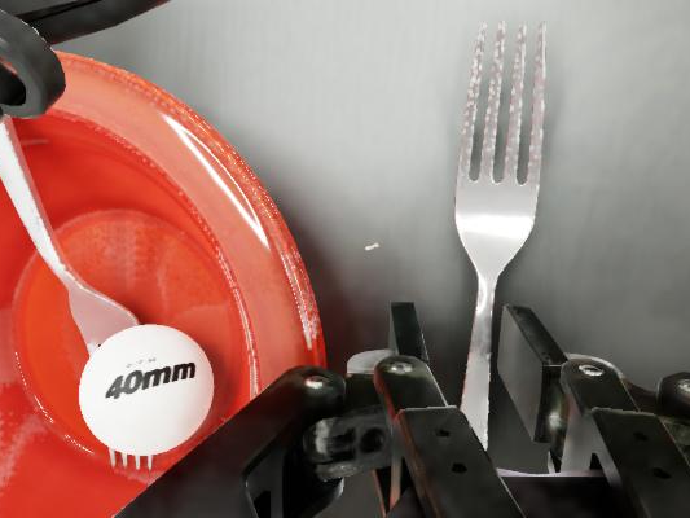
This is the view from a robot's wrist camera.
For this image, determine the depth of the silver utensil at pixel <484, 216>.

17.8 centimetres

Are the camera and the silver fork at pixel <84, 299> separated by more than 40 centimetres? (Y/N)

N

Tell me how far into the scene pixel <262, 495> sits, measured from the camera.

10.3 centimetres

